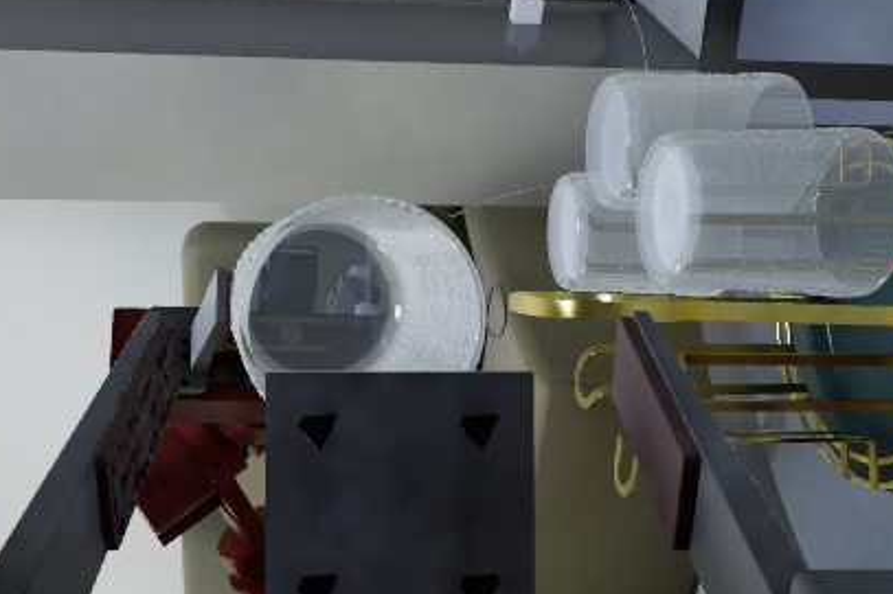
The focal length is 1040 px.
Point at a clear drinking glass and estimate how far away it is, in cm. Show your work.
Position in the image: (731, 191)
Edges: (772, 129), (772, 290)
Size in pixels = 290 - 129 = 161 px
Actual size ~ 7.2 cm
Depth = focal length * actual size / size in pixels = 1040 * 7.2 / 161 = 46.5 cm
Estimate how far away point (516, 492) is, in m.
0.104
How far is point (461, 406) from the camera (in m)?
0.104
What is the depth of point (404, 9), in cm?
203.1
